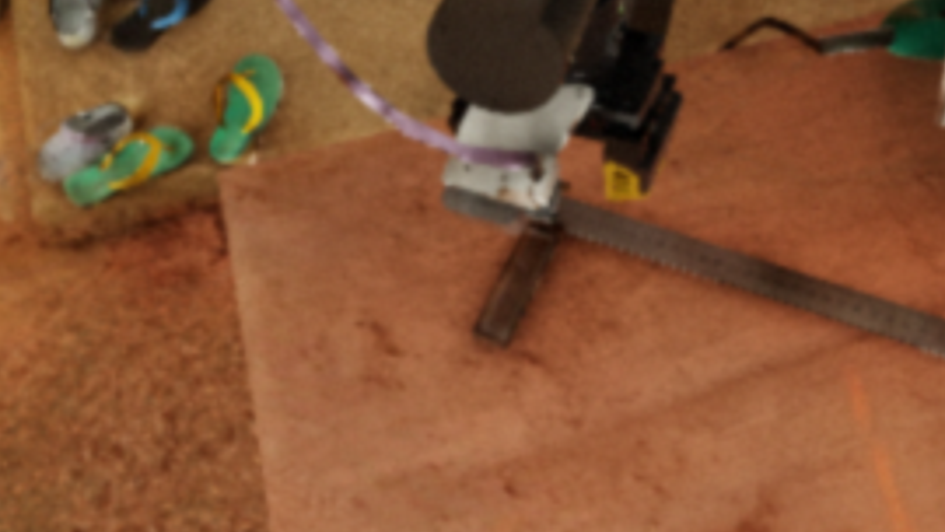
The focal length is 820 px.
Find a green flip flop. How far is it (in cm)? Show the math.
Position in the image: (106, 173)
Edge pixels: (65, 192), (189, 136)
Span in the image = √((189 − 65)² + (192 − 136)²) = 136 px
Real span ≈ 23.6 cm
Distance from the camera = focal length × real span ÷ span in the image = 820 × 23.6 ÷ 136 = 142.3 cm
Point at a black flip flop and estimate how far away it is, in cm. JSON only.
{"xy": [138, 29], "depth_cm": 156.8}
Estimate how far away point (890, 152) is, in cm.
59.3
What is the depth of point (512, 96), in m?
0.334
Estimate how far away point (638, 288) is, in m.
0.554
